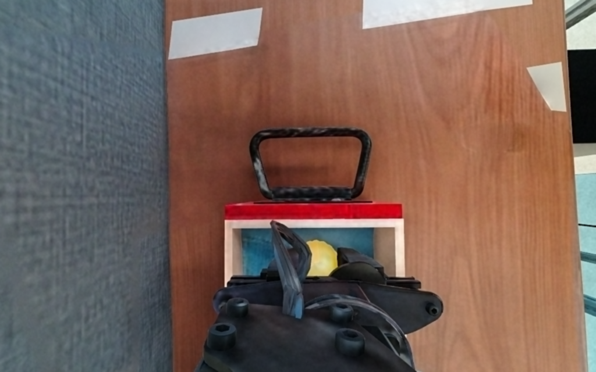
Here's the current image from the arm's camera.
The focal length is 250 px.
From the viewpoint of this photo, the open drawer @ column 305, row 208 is 6.2 inches away.
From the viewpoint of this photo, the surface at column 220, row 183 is 9.6 inches away.
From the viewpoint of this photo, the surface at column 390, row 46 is 9.6 inches away.
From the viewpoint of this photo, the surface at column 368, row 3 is 9.7 inches away.
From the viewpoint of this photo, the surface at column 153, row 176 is 9.3 inches away.
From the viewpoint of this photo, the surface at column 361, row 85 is 9.6 inches away.
